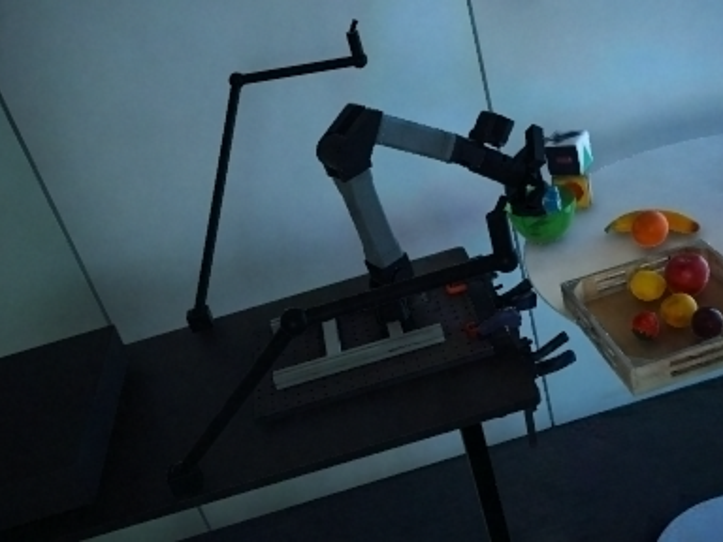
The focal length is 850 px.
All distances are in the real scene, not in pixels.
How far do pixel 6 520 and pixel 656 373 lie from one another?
111.4cm

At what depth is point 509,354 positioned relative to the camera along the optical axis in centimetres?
153.8

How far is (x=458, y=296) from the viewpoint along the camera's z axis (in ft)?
5.70

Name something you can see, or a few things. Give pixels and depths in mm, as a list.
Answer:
- plush cube [571, 145]: 1838 mm
- orange [644, 232]: 1659 mm
- large red apple [680, 277]: 1473 mm
- yellow lemon [642, 290]: 1507 mm

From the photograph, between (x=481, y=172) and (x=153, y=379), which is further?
(x=153, y=379)

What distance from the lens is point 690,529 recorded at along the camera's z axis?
236.7cm

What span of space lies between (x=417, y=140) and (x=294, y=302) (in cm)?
54.2

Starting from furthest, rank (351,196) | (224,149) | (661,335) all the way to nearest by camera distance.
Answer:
(224,149) > (351,196) > (661,335)

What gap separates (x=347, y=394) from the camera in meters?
1.55

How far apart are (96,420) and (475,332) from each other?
0.73 metres

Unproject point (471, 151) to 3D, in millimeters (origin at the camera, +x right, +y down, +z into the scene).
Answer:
(210, -228, 1616)

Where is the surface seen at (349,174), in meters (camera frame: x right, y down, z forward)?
(-0.021, -0.170, 1.490)

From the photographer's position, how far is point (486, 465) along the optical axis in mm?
1818

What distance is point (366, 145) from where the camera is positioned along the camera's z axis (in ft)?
4.89

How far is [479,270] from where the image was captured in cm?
110.0

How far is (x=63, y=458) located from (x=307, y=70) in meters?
1.00

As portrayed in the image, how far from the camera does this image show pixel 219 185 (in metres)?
1.96

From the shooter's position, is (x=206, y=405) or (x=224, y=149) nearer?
(x=206, y=405)
